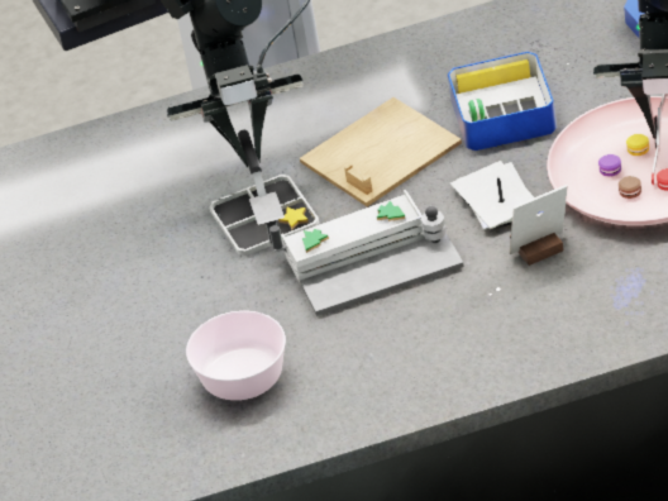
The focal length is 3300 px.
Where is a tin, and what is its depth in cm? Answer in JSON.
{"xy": [511, 114], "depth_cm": 414.0}
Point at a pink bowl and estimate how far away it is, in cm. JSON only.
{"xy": [234, 359], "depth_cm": 395.2}
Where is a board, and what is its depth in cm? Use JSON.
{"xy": [378, 163], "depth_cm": 417.1}
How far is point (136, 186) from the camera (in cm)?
422.8
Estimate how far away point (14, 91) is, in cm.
573.0
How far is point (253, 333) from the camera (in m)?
3.953
